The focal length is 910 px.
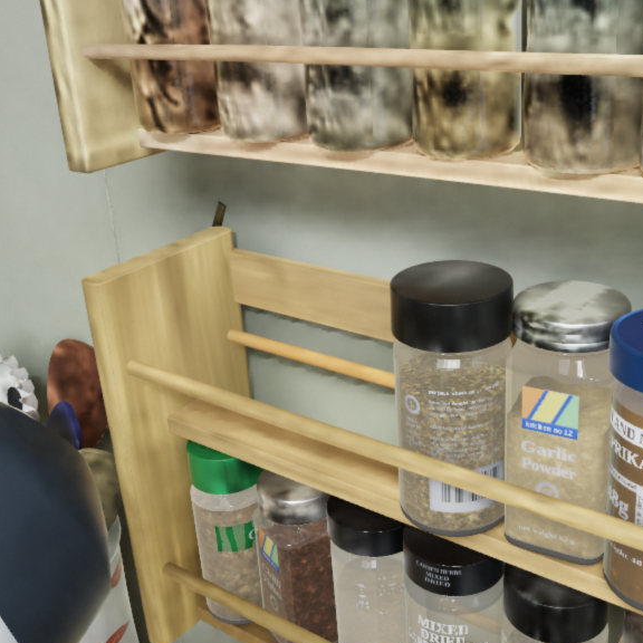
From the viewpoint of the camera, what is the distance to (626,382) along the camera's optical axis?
0.992ft

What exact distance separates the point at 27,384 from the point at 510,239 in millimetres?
408

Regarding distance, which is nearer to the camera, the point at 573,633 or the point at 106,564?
the point at 106,564

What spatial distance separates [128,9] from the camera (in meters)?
0.402

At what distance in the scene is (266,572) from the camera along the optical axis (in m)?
0.498

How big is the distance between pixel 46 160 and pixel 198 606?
0.998 feet

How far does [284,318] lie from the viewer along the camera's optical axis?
51.7 cm

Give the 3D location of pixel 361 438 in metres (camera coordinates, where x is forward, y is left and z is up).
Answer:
(0.383, -0.017, -0.049)

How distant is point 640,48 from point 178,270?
271 millimetres

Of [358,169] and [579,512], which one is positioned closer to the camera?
[579,512]

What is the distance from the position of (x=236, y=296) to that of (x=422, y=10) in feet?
0.782

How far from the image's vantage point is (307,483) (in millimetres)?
444

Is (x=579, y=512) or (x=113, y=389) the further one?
(x=113, y=389)

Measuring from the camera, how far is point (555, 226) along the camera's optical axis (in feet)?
1.275

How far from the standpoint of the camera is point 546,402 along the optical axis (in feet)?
1.112

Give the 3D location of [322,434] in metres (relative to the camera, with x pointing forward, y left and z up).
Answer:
(0.393, 0.000, -0.049)

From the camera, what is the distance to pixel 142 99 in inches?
16.44
